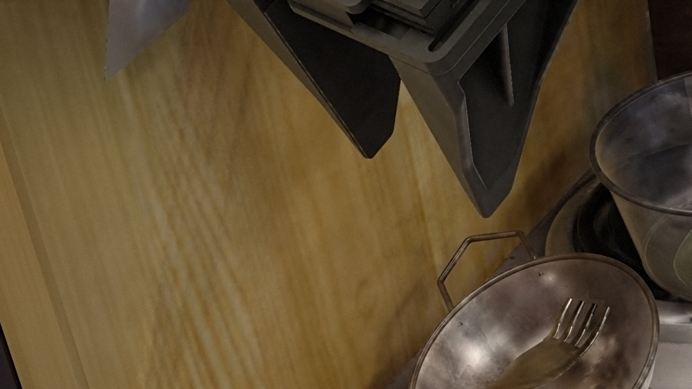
Operator: Find the distance between the fork near x=543, y=360 and the camera. No need to be exact.
Robot: 69 centimeters
Operator: So how far away from us is the surface at x=206, y=184 in this picture? No need to be exact.
Robot: 67 centimeters
Operator: What is the Euclidean distance between the surface at x=680, y=61 and the fork near x=543, y=360? No need to be exact.
Robot: 27 centimeters
Operator: For my depth test, please say which of the surface at x=292, y=109 and the surface at x=680, y=61 is the farther object.
Robot: The surface at x=680, y=61
